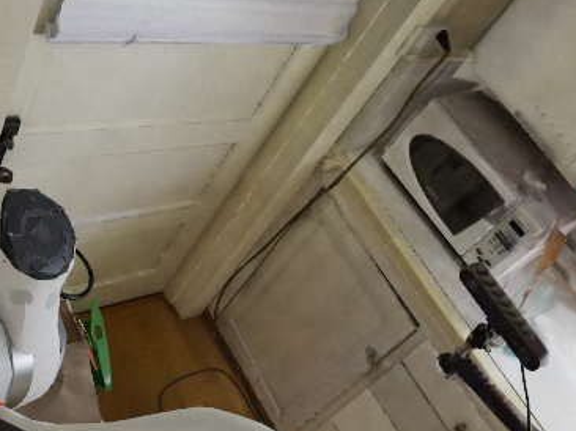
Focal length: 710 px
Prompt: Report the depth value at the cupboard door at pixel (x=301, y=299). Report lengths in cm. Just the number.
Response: 218

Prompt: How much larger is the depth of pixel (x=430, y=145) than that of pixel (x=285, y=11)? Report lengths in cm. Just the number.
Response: 38

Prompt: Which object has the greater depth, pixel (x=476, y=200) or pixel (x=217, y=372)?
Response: pixel (x=217, y=372)

